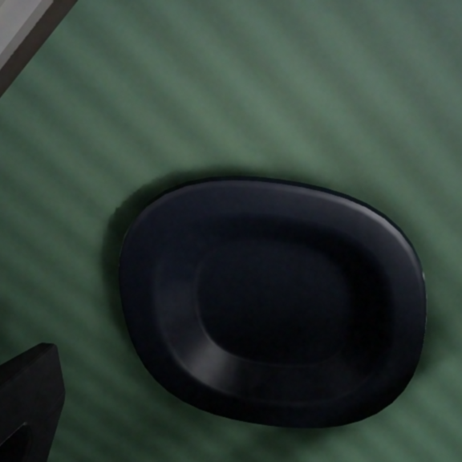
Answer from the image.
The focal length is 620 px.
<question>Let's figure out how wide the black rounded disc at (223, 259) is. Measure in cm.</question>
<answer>6.2</answer>
